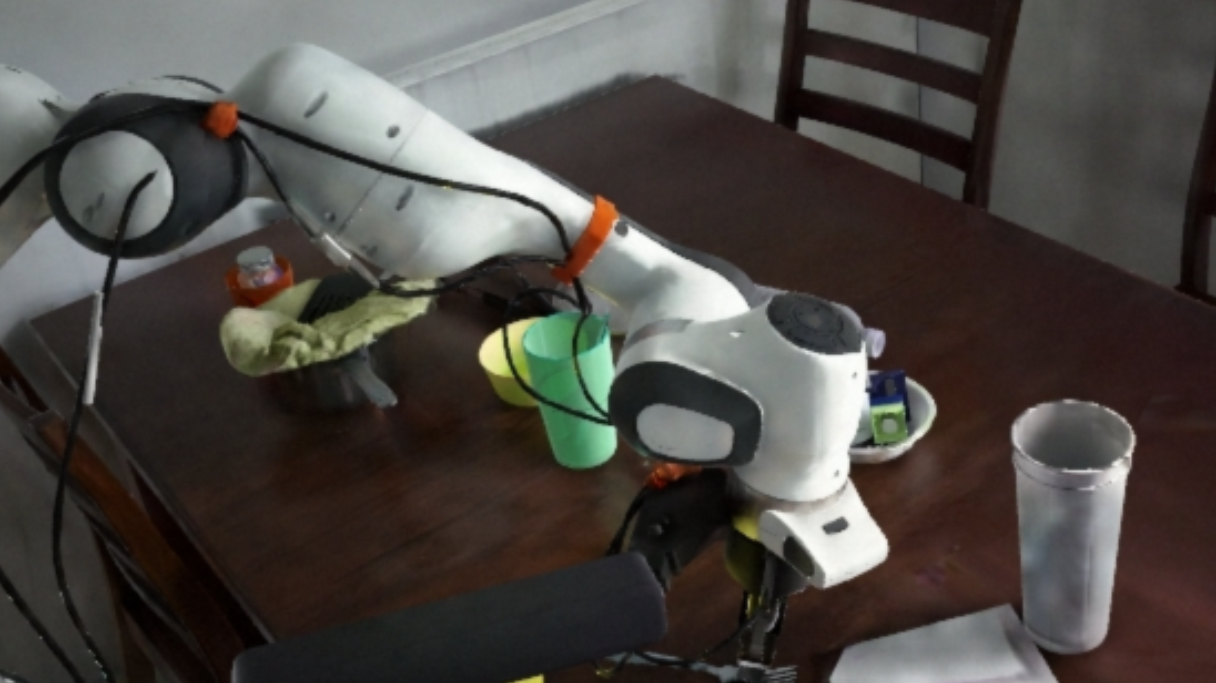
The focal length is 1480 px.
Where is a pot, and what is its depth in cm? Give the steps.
Location: (329, 393)
Edge pixels: (293, 405), (401, 363)
Span in pixels = sqrt((401 - 293)^2 + (405 - 363)^2) = 116 px
True span ≈ 12.6 cm
Distance from the camera = focal length * true span / span in pixels = 1480 * 12.6 / 116 = 160.8 cm
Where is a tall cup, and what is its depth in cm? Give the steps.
Location: (1090, 449)
Edge pixels: (1071, 401), (1071, 654)
Span in pixels = 654 - 401 = 253 px
True span ≈ 20.9 cm
Distance from the camera = focal length * true span / span in pixels = 1480 * 20.9 / 253 = 122.3 cm
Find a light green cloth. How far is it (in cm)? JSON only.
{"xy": [267, 338], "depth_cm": 159.3}
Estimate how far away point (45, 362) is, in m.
1.95
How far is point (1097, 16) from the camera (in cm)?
234.0
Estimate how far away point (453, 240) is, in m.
0.99
